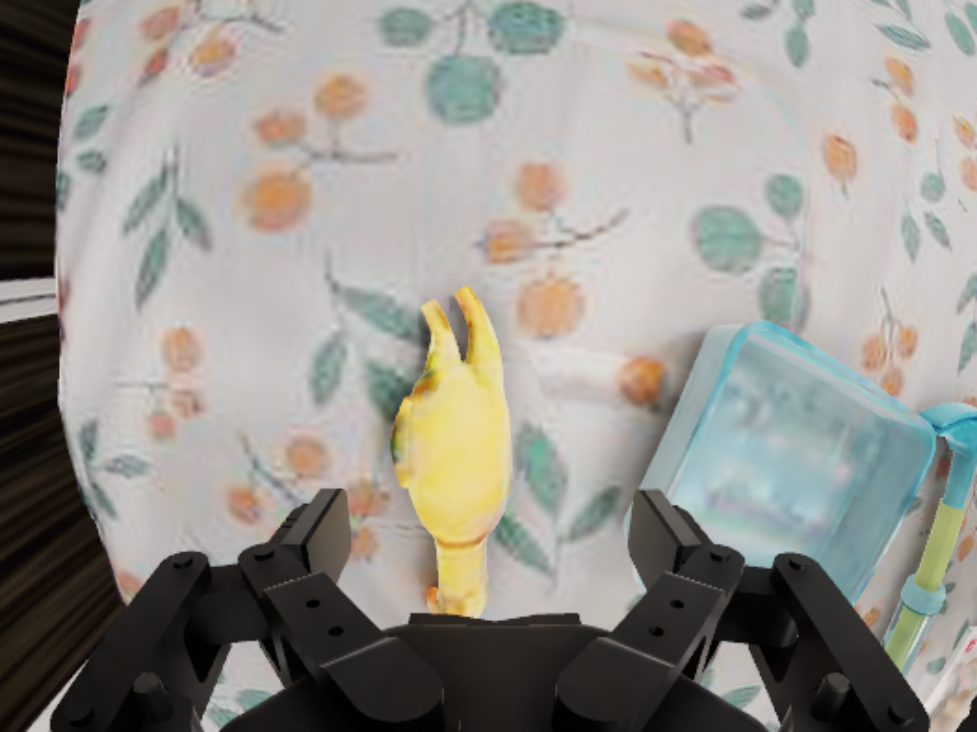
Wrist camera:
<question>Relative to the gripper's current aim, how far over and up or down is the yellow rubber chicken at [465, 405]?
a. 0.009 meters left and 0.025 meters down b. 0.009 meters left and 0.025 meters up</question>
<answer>b. 0.009 meters left and 0.025 meters up</answer>
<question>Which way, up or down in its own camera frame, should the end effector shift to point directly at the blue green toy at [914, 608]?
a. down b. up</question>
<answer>a. down</answer>
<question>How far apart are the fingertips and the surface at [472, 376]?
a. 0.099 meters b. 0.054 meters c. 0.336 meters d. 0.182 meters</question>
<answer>b. 0.054 meters</answer>
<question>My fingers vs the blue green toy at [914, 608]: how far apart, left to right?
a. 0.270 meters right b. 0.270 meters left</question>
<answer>a. 0.270 meters right</answer>
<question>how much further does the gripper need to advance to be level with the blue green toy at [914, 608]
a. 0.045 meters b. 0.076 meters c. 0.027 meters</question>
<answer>a. 0.045 meters</answer>
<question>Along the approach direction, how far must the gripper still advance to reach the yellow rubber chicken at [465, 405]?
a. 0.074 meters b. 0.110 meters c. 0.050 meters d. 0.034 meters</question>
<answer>d. 0.034 meters</answer>
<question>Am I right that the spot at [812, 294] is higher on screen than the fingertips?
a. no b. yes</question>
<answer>b. yes</answer>
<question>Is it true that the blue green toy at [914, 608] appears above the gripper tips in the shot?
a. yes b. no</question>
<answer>b. no</answer>
